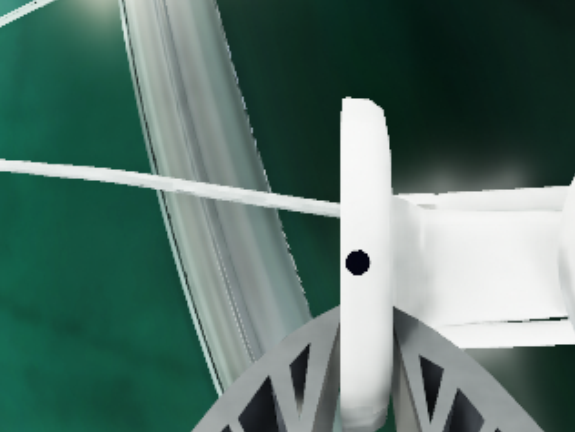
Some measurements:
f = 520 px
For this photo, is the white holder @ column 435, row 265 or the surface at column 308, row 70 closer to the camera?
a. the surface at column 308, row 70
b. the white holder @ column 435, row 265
b.
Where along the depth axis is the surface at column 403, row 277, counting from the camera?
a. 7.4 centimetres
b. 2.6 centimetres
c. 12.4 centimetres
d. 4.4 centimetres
c.
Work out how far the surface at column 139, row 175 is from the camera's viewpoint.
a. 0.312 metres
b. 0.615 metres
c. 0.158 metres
c.
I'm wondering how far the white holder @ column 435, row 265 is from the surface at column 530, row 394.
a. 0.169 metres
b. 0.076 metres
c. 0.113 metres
c.
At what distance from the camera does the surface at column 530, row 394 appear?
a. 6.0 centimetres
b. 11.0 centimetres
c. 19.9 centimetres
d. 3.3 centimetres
c.
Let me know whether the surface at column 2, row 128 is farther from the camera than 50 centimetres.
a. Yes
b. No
b.
